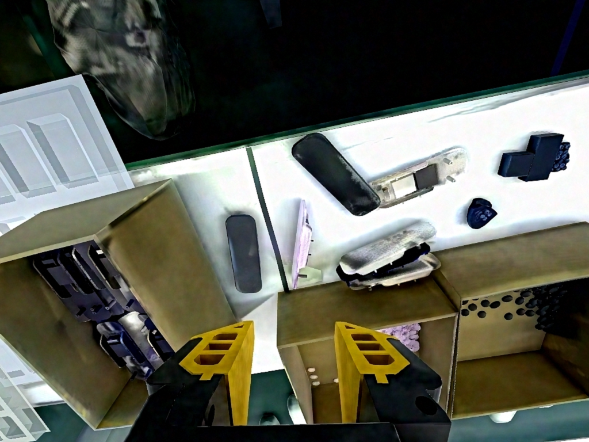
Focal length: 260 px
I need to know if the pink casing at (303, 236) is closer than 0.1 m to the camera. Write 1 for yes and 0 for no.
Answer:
0
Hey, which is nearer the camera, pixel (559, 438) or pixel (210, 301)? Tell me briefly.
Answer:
Pixel (210, 301), by the look of it.
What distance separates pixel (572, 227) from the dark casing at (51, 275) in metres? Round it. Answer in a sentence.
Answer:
I'd say 0.52 m.
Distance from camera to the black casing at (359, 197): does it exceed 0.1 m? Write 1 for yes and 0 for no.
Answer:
1
